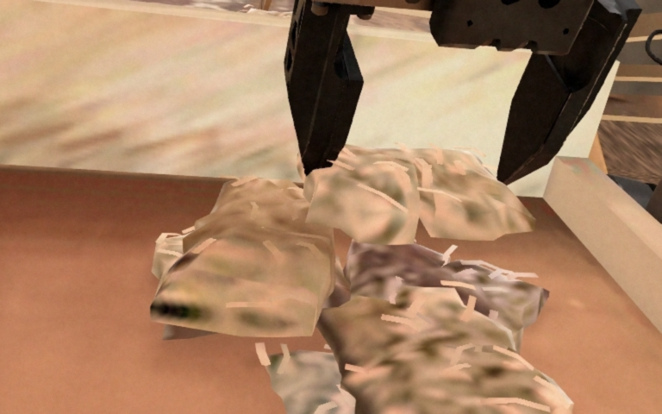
[request] distance camera pixel (290, 39)
[reply] About 0.212 m
[request] I'd like the distance from the camera to pixel (94, 329).
[reply] About 0.231 m
[request] How far away from the viewer does pixel (99, 247) sit?
[reply] About 0.273 m
[request] Which is closer: pixel (530, 254), pixel (232, 280)?
[reply] Pixel (232, 280)
[request] Let me know the depth of pixel (452, 146).
[reply] About 0.351 m
[request] In this picture, how far from the camera is pixel (628, 225)?
[reply] About 0.301 m
[request] Straight-line distance, pixel (290, 39) to pixel (99, 247)?
[reply] About 0.117 m
[request] How far is pixel (530, 254) from pixel (94, 329)?
[reply] About 0.187 m
